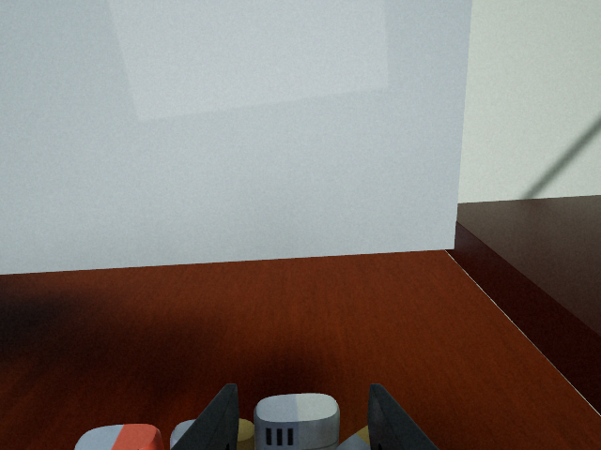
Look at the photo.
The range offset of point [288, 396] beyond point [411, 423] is 29 millimetres.
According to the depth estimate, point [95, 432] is 119 millimetres from the camera.
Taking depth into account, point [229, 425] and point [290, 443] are 22 millimetres apart.
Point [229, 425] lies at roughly 98 millimetres from the camera.
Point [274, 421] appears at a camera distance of 107 millimetres.
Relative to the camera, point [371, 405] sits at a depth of 107 millimetres.
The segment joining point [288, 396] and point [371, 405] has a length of 25 millimetres.
